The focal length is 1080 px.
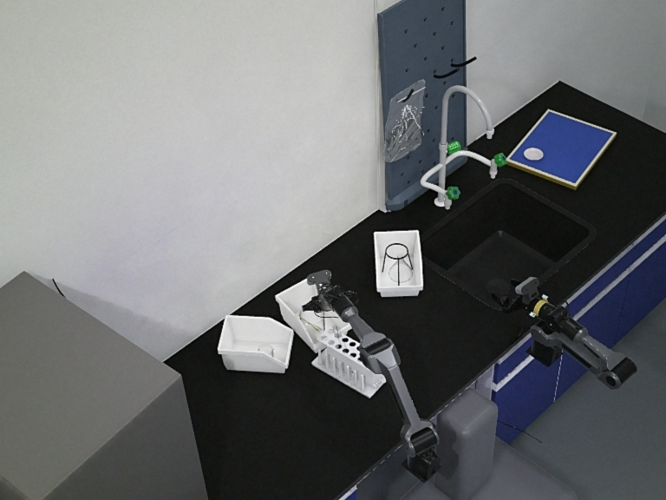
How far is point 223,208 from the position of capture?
341.1 centimetres

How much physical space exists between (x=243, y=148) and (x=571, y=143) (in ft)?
5.050

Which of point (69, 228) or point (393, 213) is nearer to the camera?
point (69, 228)

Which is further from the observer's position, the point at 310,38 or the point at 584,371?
the point at 584,371

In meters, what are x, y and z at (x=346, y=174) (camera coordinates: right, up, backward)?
(0.047, 0.267, -3.806)

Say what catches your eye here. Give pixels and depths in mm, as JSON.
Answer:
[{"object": "blue tray", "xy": [575, 137], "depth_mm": 4292}, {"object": "white bin", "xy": [241, 342], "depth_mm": 3619}, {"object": "white test tube rack", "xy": [362, 382], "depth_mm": 3423}]

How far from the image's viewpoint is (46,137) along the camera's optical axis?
9.051 feet

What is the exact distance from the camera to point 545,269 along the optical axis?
415.8 centimetres

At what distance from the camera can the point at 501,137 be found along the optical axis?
434.4 cm

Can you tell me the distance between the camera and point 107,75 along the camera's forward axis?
2800 mm

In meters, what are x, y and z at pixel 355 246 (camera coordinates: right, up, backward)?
(0.081, 0.014, -3.933)

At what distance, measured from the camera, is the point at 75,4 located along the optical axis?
8.593 ft

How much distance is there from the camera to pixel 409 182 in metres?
4.052

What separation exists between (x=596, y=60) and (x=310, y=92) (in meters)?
1.839

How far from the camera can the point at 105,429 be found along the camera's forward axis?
2528 millimetres

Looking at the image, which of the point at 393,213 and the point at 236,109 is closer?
the point at 236,109

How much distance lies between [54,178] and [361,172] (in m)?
1.323

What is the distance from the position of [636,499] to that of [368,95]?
1.765 meters
